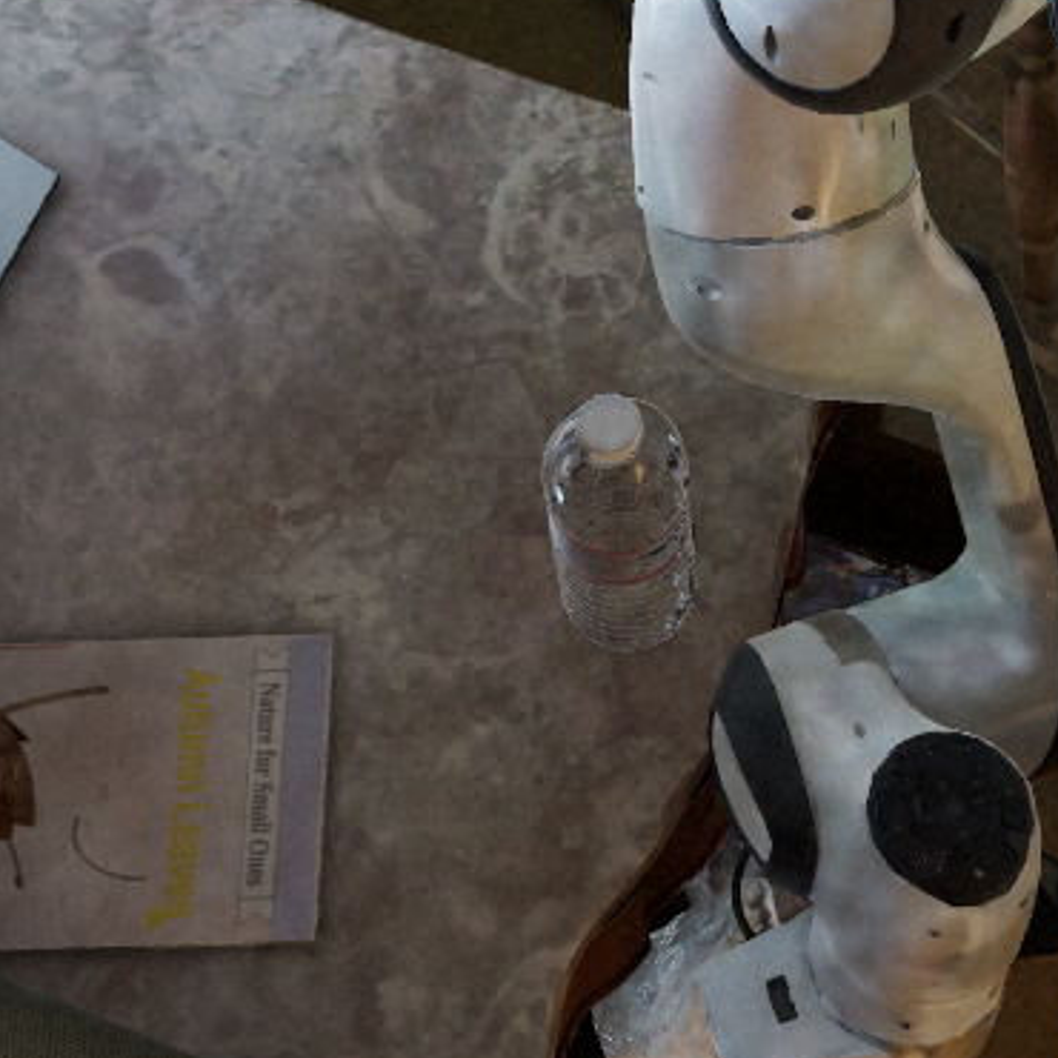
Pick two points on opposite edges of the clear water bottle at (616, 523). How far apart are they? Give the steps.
True span ≈ 6.1 cm
Edge pixels: (552, 533), (688, 512)
Apparent span = √((688 − 552)² + (533 − 512)²) = 138 px
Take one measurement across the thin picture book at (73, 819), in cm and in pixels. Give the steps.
True span ≈ 14.9 cm
Edge pixels: (68, 641), (78, 949)
Apparent span = √((78 − 68)² + (949 − 641)²) = 308 px
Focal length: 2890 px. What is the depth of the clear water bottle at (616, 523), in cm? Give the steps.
Depth = focal length × true span / apparent span = 2890 × 6.1 / 138 = 127.7 cm
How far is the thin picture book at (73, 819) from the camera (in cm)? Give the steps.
Depth = focal length × true span / apparent span = 2890 × 14.9 / 308 = 139.8 cm
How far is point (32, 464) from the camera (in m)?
1.42
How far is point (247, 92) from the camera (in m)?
1.51
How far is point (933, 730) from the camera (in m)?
1.17
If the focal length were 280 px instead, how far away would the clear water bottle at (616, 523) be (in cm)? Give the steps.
Depth = focal length × true span / apparent span = 280 × 6.1 / 138 = 12.4 cm
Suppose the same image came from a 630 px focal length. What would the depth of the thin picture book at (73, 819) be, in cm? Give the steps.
Depth = focal length × true span / apparent span = 630 × 14.9 / 308 = 30.5 cm
